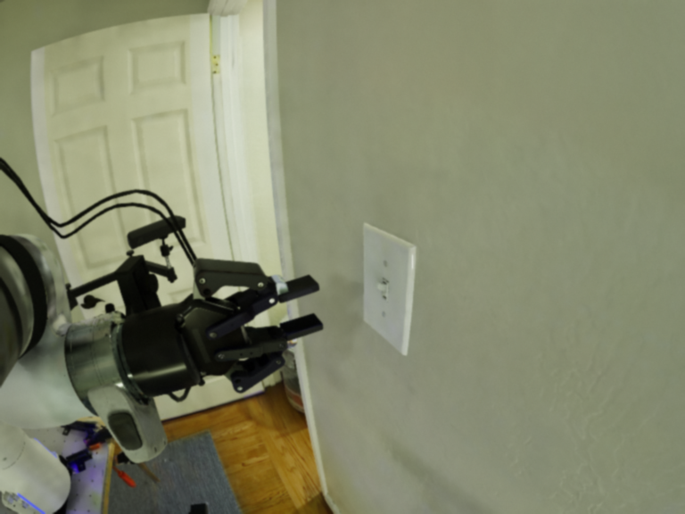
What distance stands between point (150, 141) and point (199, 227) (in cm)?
43.4

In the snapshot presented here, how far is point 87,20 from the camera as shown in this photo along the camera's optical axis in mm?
712

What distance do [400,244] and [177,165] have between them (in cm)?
116.3

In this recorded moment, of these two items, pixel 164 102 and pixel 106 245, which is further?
pixel 106 245

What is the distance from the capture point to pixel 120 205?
269 mm

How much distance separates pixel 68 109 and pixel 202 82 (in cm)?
58.7

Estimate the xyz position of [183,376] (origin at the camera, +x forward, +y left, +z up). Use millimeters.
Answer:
(206, 125, -93)

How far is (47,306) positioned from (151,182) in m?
1.110

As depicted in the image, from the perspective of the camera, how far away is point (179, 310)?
21.8 cm

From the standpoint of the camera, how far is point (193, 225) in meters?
1.224

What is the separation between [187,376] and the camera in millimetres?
208

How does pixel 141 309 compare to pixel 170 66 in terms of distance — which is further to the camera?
pixel 170 66

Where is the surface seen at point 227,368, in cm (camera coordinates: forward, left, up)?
(25.4, 10.4, -10.1)

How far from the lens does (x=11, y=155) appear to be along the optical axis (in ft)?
2.405

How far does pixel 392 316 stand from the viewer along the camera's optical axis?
1.026ft

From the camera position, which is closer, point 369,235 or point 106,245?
point 369,235

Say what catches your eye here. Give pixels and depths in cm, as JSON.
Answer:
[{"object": "light switch plate", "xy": [379, 311], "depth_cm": 33.4}]

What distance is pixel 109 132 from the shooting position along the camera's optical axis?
898 millimetres
